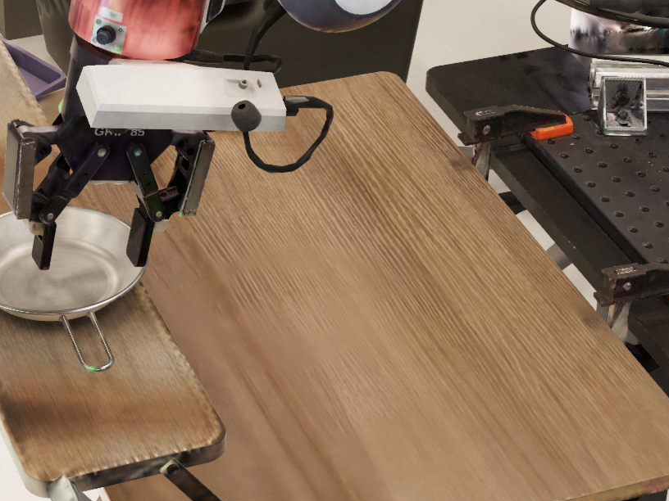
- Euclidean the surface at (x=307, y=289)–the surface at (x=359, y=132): 0.26 meters
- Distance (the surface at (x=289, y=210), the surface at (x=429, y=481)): 0.38 meters
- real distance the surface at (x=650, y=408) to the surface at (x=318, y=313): 0.28 meters
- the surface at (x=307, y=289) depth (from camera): 1.94 meters
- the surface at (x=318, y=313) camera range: 1.92 meters
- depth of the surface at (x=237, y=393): 1.82 meters
